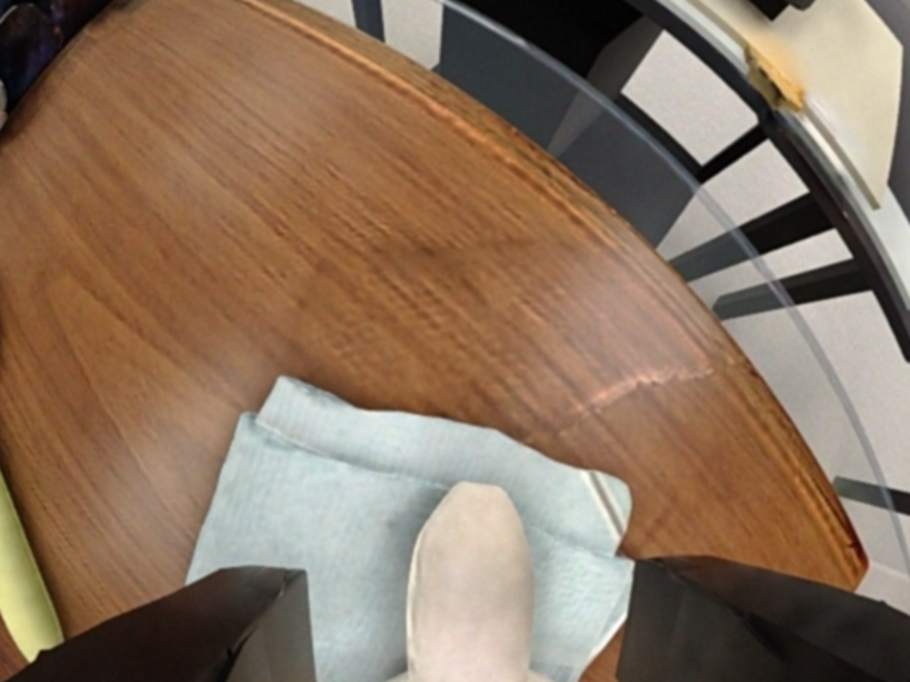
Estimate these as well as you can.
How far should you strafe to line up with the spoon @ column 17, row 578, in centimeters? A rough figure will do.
left: 14 centimeters

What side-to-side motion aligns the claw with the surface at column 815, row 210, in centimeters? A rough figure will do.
right: 27 centimeters

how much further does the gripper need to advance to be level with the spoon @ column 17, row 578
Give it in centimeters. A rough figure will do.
approximately 3 centimeters

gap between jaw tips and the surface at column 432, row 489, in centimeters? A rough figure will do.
approximately 4 centimeters

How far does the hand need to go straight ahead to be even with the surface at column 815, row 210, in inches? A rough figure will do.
approximately 5 inches

